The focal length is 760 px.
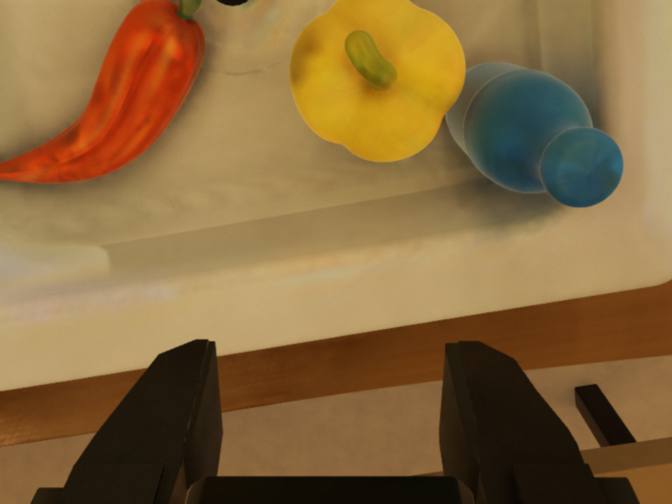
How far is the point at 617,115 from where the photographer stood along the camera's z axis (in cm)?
21.0

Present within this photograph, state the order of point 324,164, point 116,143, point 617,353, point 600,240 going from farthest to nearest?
point 617,353, point 324,164, point 116,143, point 600,240

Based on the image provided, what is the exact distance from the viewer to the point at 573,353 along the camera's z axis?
0.338 meters

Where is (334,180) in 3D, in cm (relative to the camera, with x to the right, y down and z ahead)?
(0.0, -2.5, 27.2)

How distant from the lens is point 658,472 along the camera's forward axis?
37.2 cm

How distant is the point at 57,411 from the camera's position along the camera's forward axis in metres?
0.344

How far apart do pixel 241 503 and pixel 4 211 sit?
0.233m

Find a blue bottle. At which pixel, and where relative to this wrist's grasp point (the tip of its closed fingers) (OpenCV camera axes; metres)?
[571,156], offset (0.052, -0.046, 0.018)

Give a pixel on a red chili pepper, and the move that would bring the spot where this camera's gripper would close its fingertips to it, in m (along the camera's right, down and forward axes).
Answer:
(148,81), offset (-0.057, -0.078, 0.090)

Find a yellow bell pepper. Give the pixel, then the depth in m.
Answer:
(381, 60), 0.191 m

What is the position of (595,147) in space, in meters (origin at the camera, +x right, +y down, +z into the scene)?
(0.056, -0.022, 0.164)

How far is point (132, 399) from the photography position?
12.2 cm

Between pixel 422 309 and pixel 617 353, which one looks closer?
pixel 422 309

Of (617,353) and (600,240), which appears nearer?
(600,240)

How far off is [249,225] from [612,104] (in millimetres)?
117

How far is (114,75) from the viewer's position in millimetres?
236

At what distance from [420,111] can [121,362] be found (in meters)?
0.116

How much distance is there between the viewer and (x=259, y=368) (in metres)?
0.339

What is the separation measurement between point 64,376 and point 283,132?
4.28 inches

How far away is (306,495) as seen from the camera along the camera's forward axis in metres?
0.072
